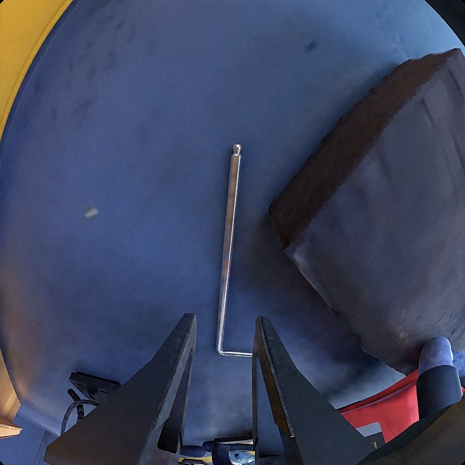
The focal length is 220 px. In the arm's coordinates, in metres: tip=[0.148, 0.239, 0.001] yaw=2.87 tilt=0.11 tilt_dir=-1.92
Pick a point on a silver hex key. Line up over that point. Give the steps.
Silver hex key: at (234, 192)
Spot straight below the gripper: (227, 286)
Gap right in the picture ≈ 0.000 m
Gap up in the picture ≈ 0.053 m
Picture right, in the arm's axes = (cos(yaw), sin(yaw)) = (cos(2.87), sin(2.87)) = (-0.963, 0.268)
Picture up, in the arm's axes = (-sin(yaw), cos(yaw)) = (-0.268, -0.963)
Move = gap right × picture right + gap up × picture up = 0.000 × (-0.963, 0.268) + 0.053 × (-0.268, -0.963) = (-0.014, -0.051) m
Target = tip + move = (0.148, 0.239) + (-0.014, -0.051) = (0.134, 0.188) m
Distance to move = √((-0.014)² + (-0.051)²) = 0.053 m
Lined up already (within 0.02 m)? 0.053 ≥ 0.02, so no
